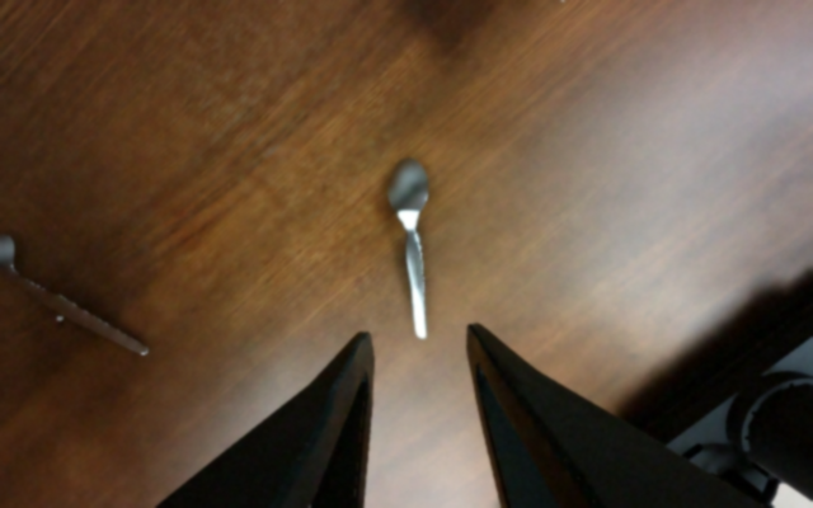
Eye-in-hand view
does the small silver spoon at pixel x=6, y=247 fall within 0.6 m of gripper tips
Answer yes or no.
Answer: yes
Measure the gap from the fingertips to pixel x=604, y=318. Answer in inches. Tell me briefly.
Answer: Straight-line range from the fingertips to pixel x=604, y=318: 7.0 in.
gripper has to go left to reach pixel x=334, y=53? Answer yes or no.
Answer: yes
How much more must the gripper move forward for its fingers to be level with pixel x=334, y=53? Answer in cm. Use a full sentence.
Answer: To be level with pixel x=334, y=53, the gripper must still advance 15.1 cm.
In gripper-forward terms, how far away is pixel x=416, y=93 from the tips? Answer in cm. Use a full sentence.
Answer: Measured along the approach axis, the fingertips are short of pixel x=416, y=93 by 14.1 cm.
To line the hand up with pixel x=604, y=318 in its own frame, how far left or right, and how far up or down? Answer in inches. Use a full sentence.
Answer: The sideways and vertical offset from the gripper's axis to pixel x=604, y=318 is 5.7 in right and 2.3 in down.
